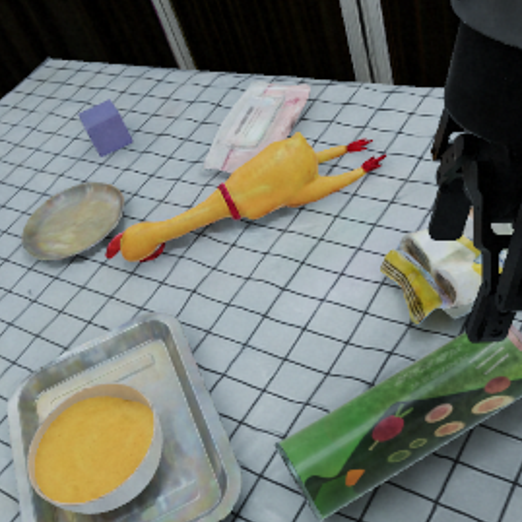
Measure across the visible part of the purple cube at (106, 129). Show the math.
True size ≈ 6.4 cm
Endpoints: (95, 106), (116, 149)
Apparent size = √((116 − 95)² + (149 − 106)²) = 48 px
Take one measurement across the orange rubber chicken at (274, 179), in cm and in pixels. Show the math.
True size ≈ 33.4 cm
Endpoints: (106, 250), (371, 139)
Apparent size = √((371 − 106)² + (250 − 139)²) = 287 px
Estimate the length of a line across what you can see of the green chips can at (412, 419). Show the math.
True size ≈ 6.3 cm
Endpoints: (388, 378), (431, 451)
Apparent size = √((431 − 388)² + (451 − 378)²) = 85 px
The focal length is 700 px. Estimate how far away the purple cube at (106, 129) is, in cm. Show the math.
Distance = focal length × true size / apparent size = 700 × 6.4 / 48 = 93.3 cm
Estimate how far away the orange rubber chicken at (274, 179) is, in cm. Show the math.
Distance = focal length × true size / apparent size = 700 × 33.4 / 287 = 81.5 cm
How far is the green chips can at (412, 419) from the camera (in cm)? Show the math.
Distance = focal length × true size / apparent size = 700 × 6.3 / 85 = 51.9 cm
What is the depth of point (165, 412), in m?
0.649
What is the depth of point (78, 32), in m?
1.380
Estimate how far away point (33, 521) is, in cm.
58.8
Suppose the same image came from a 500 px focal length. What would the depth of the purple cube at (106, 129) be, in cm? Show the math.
Distance = focal length × true size / apparent size = 500 × 6.4 / 48 = 66.7 cm
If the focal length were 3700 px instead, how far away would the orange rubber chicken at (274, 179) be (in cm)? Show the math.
Distance = focal length × true size / apparent size = 3700 × 33.4 / 287 = 430.6 cm
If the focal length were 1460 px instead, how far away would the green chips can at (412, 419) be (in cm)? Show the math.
Distance = focal length × true size / apparent size = 1460 × 6.3 / 85 = 108.2 cm
